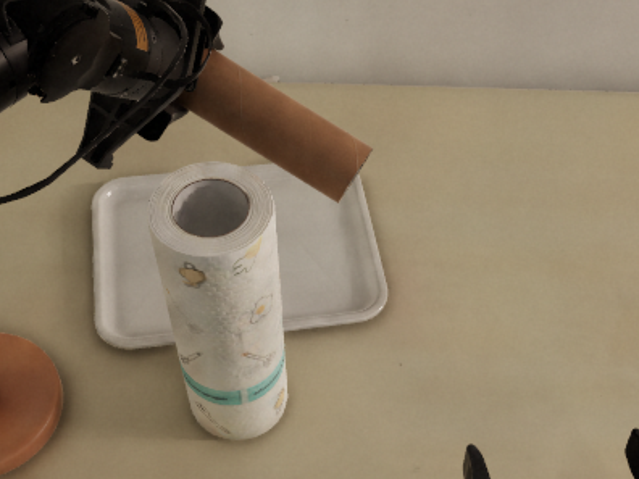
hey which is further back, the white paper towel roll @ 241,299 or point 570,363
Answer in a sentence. It's point 570,363.
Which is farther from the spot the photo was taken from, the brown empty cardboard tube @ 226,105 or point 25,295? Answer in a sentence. Point 25,295 is the farther one.
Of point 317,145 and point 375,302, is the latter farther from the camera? yes
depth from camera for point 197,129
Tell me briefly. Maybe 39.3 inches.
